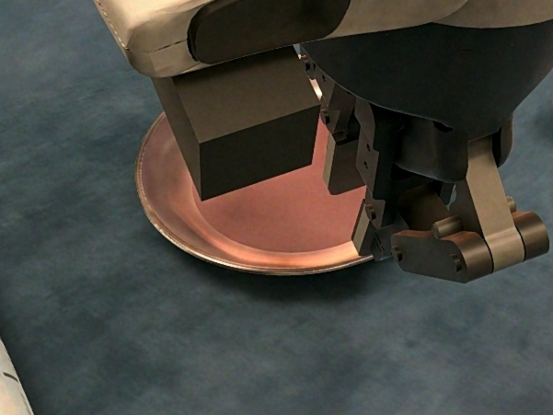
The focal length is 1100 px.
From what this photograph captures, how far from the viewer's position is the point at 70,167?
49.5 cm

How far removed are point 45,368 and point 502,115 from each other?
218 mm

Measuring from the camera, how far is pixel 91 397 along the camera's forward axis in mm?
400

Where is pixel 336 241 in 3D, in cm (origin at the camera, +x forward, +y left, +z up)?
(44.2, -2.4, -1.4)

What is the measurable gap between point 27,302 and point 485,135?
0.228 metres

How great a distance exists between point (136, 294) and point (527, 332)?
152 millimetres

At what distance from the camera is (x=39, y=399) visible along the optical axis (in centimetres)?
40.2

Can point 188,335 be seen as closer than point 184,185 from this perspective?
Yes

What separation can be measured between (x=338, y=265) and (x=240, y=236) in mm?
52

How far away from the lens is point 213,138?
0.679 feet

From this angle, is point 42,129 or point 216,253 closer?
point 216,253

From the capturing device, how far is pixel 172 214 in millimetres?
458

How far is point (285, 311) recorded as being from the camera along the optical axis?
42.1 cm

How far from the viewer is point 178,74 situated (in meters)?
0.208

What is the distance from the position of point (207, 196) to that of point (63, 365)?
0.205m

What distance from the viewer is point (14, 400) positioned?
356mm

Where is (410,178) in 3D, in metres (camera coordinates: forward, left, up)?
(0.325, -0.040, 0.008)

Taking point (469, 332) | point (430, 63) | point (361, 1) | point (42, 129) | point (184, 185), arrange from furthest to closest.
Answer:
point (42, 129)
point (184, 185)
point (469, 332)
point (430, 63)
point (361, 1)

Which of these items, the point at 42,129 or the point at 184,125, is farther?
the point at 42,129

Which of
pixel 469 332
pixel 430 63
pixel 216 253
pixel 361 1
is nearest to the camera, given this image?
pixel 361 1

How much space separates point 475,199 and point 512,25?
7.4 centimetres

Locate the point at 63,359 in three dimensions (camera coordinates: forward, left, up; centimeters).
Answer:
(41.5, 8.1, -5.7)

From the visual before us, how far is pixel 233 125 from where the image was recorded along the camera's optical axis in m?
0.208
